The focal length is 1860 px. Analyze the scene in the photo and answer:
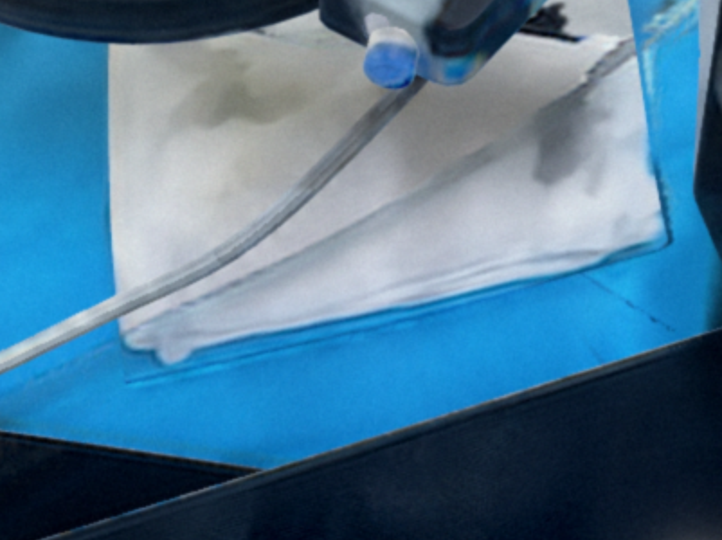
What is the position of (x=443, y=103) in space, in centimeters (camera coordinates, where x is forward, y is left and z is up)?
(37.3, -1.7, 3.3)

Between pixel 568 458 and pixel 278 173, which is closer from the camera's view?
pixel 568 458

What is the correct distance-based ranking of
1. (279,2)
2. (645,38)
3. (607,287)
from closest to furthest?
1. (279,2)
2. (607,287)
3. (645,38)

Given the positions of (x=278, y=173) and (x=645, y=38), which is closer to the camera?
(x=278, y=173)

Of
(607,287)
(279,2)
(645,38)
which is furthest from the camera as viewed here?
(645,38)

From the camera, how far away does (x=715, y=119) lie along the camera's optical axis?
28.6 centimetres

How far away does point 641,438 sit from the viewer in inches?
12.09

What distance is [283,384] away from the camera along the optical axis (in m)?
0.34

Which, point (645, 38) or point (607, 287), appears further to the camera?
point (645, 38)

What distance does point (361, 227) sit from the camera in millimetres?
354

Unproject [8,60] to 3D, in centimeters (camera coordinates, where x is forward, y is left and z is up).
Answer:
(38.4, 7.3, 4.3)

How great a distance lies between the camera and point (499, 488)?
11.88 inches

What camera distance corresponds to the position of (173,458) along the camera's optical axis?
1.039 ft

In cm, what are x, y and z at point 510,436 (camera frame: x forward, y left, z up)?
(30.7, -2.5, -2.8)

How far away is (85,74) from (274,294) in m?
0.07

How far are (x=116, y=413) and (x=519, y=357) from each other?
2.91 inches

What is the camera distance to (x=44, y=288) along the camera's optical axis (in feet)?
1.15

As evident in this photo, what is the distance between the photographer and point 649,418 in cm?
30.9

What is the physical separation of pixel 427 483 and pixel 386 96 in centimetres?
6.4

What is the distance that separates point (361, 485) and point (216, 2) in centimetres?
8.2

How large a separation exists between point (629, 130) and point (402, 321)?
6.3 centimetres

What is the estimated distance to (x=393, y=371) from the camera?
1.108 ft

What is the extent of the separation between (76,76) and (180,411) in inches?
3.34
